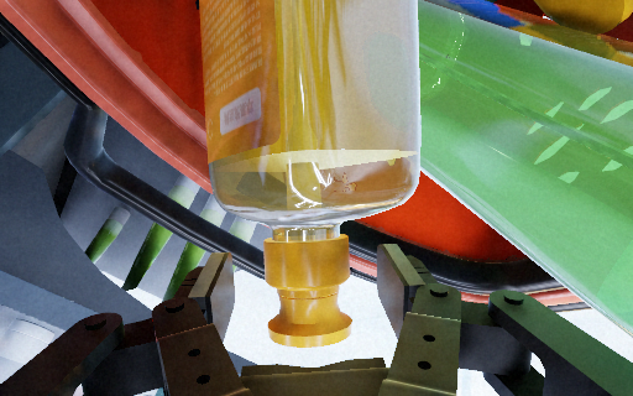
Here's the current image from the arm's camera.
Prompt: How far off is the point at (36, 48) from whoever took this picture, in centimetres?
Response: 16.8cm.

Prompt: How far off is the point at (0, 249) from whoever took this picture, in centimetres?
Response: 31.8cm.

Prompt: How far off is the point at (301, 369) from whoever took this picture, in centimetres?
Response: 8.6cm.

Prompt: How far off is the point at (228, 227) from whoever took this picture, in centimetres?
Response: 68.5cm.

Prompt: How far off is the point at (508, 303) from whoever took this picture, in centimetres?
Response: 10.6cm.

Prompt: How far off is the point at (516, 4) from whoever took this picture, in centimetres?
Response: 33.8cm.

